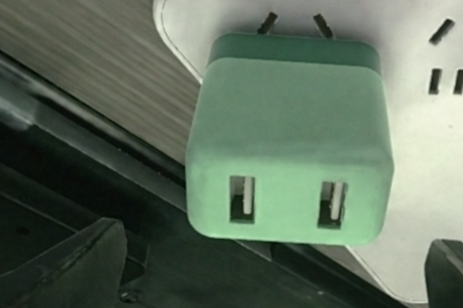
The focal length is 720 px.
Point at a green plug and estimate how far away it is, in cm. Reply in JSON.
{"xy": [305, 141], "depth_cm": 13.8}
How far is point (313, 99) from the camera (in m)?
0.15
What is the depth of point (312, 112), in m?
0.14
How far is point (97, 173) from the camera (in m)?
0.27
